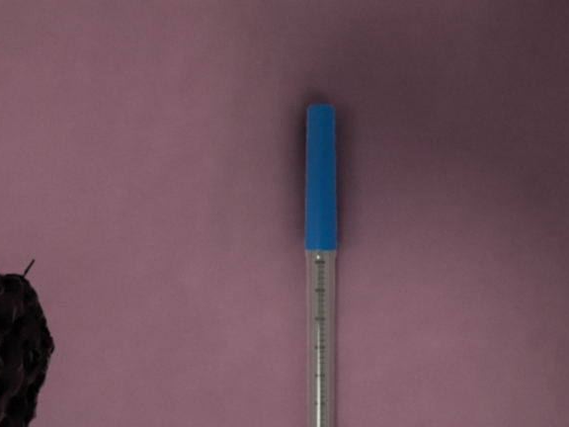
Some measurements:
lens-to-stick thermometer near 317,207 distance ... 6.0 inches
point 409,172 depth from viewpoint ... 6.2 inches
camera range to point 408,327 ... 6.2 inches
